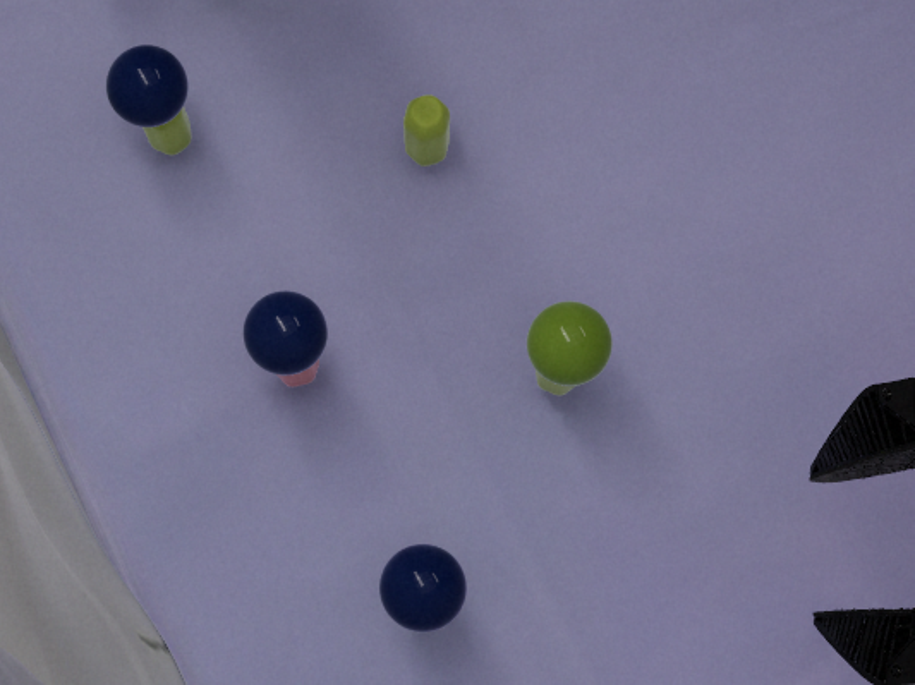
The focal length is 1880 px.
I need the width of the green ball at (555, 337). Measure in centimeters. about 3.4 cm
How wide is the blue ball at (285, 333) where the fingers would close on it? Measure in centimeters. about 3.4 cm
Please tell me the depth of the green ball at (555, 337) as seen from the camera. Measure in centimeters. about 75.1 cm
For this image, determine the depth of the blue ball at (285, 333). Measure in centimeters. about 75.5 cm
